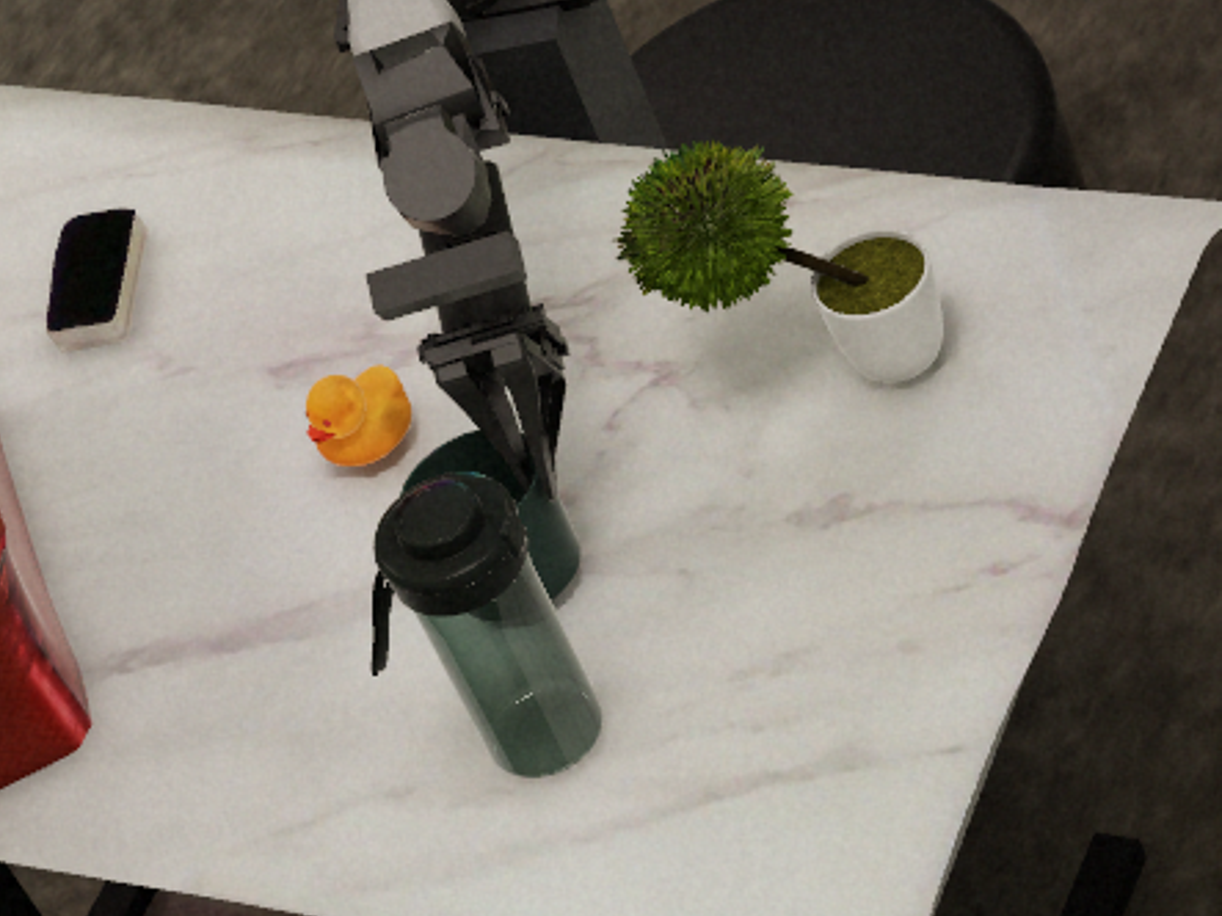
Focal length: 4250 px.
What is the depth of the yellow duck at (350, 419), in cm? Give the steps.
Physical size ≈ 7.1 cm
Edge pixels: (309, 428), (410, 406)
Size in the image = √((410 − 309)² + (428 − 406)²) = 103 px
Depth = focal length × physical size ÷ size in the image = 4250 × 7.1 ÷ 103 = 293.0 cm
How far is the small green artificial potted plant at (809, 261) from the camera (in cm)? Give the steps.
Physical size ≈ 20.9 cm
Edge pixels: (626, 192), (940, 310)
Size in the image = √((940 − 626)² + (310 − 192)²) = 335 px
Depth = focal length × physical size ÷ size in the image = 4250 × 20.9 ÷ 335 = 265.1 cm
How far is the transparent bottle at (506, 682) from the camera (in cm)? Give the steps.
Physical size ≈ 7.3 cm
Edge pixels: (464, 705), (573, 649)
Size in the image = √((573 − 464)² + (705 − 649)²) = 123 px
Depth = focal length × physical size ÷ size in the image = 4250 × 7.3 ÷ 123 = 252.2 cm
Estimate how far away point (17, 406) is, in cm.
295.2
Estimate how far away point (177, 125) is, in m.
3.09
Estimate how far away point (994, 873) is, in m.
3.33
